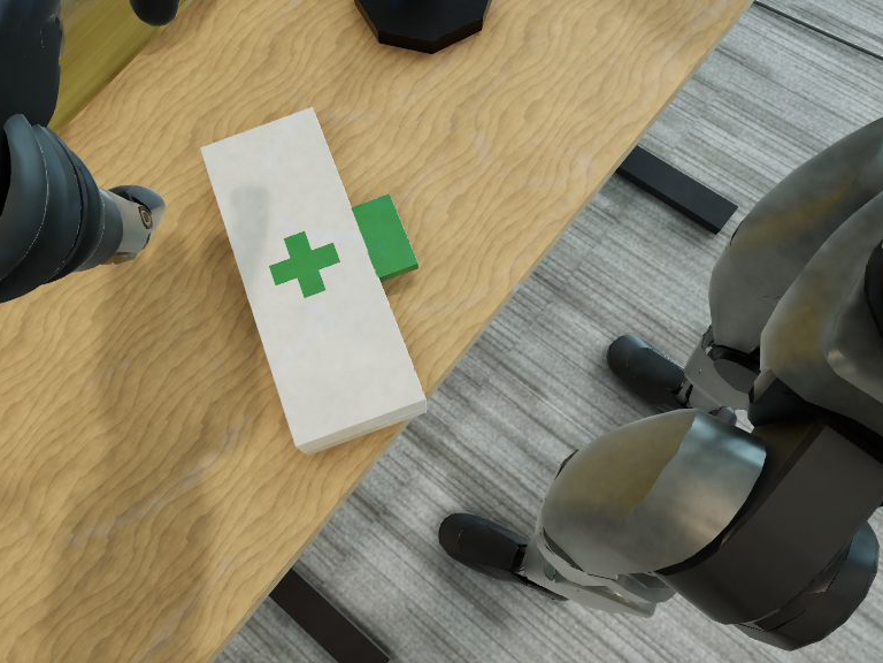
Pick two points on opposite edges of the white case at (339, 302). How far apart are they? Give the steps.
True size ≈ 15.1 cm
Endpoints: (281, 118), (380, 429)
Size in pixels = √((380 - 281)² + (429 - 118)²) = 326 px
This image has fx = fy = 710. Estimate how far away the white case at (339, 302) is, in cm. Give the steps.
Distance = focal length · true size / size in pixels = 710 · 15.1 / 326 = 32.9 cm
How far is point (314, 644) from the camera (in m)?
1.01
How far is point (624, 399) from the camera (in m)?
1.06
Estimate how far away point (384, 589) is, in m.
1.02
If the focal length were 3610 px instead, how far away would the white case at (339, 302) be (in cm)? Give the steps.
Distance = focal length · true size / size in pixels = 3610 · 15.1 / 326 = 167.2 cm
